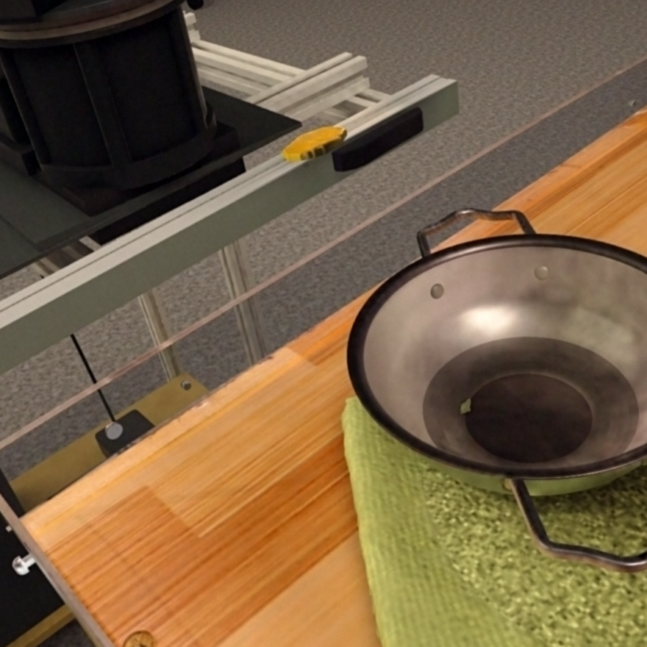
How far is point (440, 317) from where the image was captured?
0.259 meters

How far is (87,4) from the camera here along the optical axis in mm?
338

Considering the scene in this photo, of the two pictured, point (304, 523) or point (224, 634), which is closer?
point (224, 634)

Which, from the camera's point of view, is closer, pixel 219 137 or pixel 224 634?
pixel 224 634

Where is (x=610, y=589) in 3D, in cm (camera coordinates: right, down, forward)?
(6.6, 6.1, 19.2)

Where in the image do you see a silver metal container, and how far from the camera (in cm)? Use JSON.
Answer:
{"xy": [609, 373], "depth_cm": 24.2}

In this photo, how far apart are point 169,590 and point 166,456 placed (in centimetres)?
5.0

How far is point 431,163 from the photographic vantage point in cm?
165.5

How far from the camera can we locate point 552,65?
1944mm

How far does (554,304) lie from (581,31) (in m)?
2.044

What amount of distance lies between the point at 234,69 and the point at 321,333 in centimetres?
35.8

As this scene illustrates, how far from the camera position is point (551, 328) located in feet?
0.843

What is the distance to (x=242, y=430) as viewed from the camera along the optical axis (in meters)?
0.266

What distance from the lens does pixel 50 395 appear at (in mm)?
1262

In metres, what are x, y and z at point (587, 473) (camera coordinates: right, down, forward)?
(0.058, 0.033, 0.182)

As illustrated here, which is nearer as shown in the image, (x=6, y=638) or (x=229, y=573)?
(x=229, y=573)

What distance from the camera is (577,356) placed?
250 millimetres

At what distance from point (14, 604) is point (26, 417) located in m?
0.468
